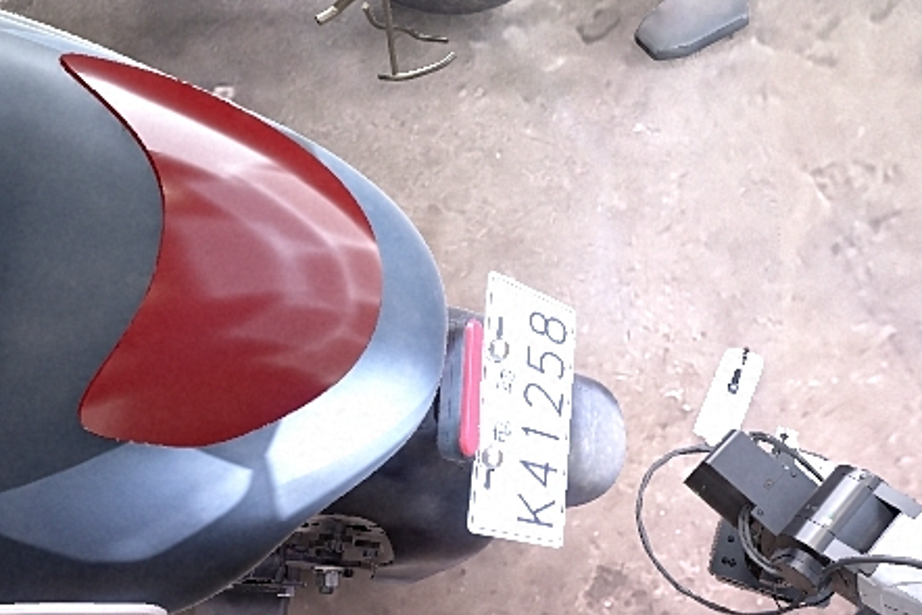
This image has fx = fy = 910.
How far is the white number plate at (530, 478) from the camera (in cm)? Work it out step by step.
Actual span ≈ 17.9 cm
Edges: (514, 539), (535, 290)
Apparent span = √((535 − 514)² + (539 − 290)²) = 250 px
Distance from the camera = focal length × actual span / apparent span = 910 × 17.9 / 250 = 65.2 cm
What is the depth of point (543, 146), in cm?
116.4
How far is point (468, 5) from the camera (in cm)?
122.2
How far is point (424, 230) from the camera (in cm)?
113.2
